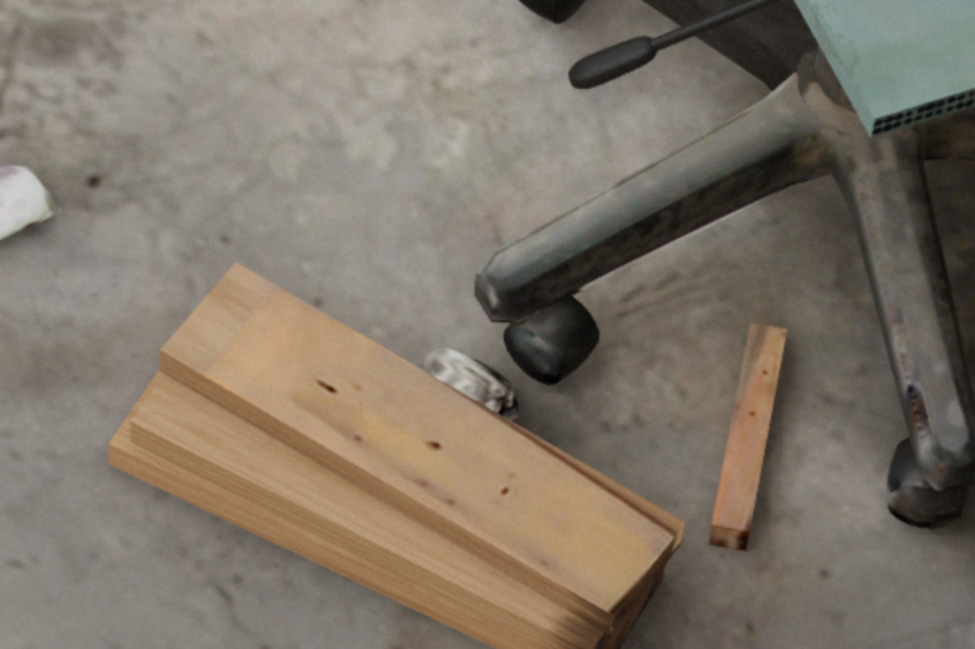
1. How wide does the hand have to open to take the wooden planks seen at [588, 557] (meters)? Roughly is fine.
0.1
2. Actual length of the wooden planks seen at [588, 557], please. Report lengths in meters. Roughly is fine.
0.4
3. What depth would a depth sensor at the camera report for the wooden planks seen at [588, 557] (meters)? Roughly is fine.
3.6
